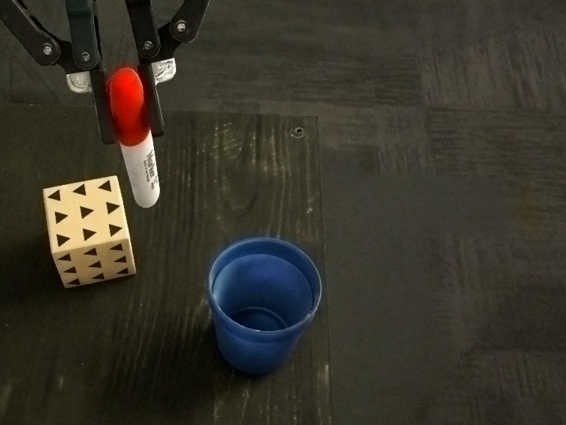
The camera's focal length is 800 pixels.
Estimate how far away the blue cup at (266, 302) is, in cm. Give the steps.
Actual size ~ 9.6 cm
Opposite edges: (253, 237), (280, 366)
Size in the image = sqrt((280 - 253)**2 + (366 - 237)**2) = 132 px
Distance = focal length * actual size / size in the image = 800 * 9.6 / 132 = 58.2 cm
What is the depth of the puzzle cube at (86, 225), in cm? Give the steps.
Actual size ~ 7.8 cm
Opposite edges: (78, 182), (97, 281)
Size in the image = sqrt((97 - 78)**2 + (281 - 182)**2) = 101 px
Distance = focal length * actual size / size in the image = 800 * 7.8 / 101 = 61.8 cm
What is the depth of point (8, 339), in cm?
59.5
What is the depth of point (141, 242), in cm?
64.4
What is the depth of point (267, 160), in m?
0.69
